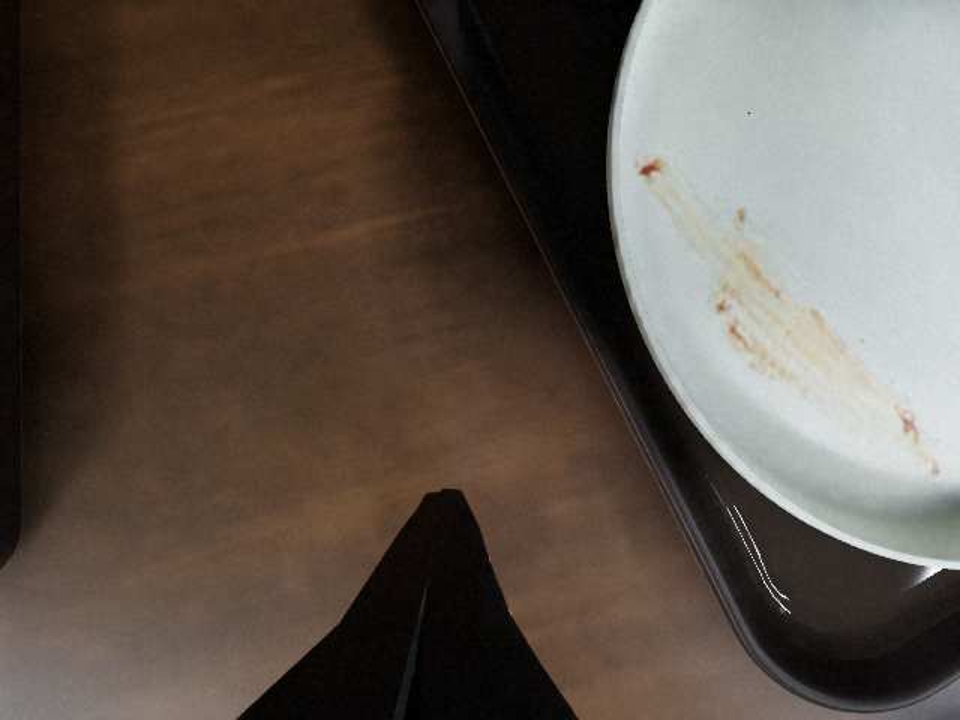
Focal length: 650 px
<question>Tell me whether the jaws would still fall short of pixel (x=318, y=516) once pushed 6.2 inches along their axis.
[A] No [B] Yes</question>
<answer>[A]</answer>
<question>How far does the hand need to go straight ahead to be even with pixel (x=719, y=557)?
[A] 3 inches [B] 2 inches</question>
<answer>[B]</answer>
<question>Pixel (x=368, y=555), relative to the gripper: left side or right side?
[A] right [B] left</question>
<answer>[B]</answer>
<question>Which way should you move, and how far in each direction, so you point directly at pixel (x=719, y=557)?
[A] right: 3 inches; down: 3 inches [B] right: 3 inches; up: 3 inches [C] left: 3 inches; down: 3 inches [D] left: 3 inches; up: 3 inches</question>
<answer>[A]</answer>
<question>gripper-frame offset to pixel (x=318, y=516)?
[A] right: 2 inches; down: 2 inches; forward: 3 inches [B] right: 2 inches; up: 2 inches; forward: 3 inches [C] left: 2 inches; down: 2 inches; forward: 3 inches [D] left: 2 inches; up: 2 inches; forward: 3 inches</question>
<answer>[C]</answer>
